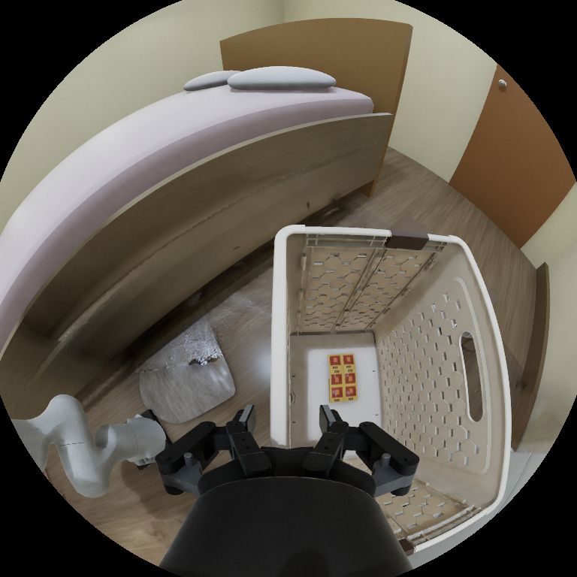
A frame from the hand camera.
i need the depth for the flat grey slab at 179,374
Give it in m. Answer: about 0.615 m
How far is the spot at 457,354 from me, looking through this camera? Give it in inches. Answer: about 9.7 in
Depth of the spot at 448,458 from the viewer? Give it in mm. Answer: about 196 mm
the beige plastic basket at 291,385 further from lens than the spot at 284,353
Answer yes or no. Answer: yes
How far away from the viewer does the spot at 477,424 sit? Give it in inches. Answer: about 6.6 in
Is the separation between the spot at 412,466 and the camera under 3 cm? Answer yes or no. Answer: no
